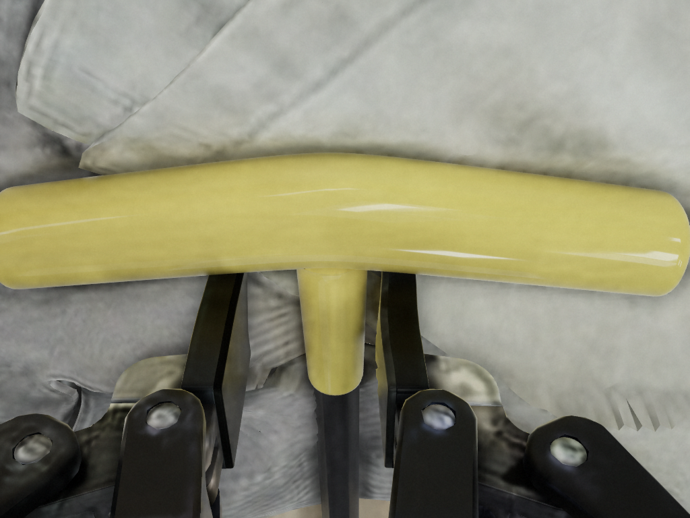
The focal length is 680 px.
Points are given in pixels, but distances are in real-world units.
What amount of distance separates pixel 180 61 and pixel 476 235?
0.06 metres

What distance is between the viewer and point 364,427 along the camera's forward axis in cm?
17.5

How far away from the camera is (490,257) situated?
4.68 inches

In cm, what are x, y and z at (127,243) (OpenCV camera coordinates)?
(-3.9, -0.3, 12.0)

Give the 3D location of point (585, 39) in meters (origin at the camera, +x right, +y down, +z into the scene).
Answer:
(0.040, -0.036, 0.111)

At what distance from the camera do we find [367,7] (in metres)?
0.10

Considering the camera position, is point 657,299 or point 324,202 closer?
point 324,202

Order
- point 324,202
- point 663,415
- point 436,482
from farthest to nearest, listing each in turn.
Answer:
point 663,415 → point 324,202 → point 436,482

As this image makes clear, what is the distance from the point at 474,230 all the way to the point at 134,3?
0.07 m

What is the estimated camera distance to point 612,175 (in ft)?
0.41

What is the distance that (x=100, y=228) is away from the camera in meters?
0.12

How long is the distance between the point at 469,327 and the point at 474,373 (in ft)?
0.08

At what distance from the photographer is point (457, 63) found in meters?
0.11

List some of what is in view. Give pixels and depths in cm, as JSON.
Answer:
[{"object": "yellow handle hex key", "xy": [170, 208], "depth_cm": 11.8}]

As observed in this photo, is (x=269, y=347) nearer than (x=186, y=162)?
No

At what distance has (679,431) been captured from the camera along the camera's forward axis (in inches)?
5.34

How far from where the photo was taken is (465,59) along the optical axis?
0.11m
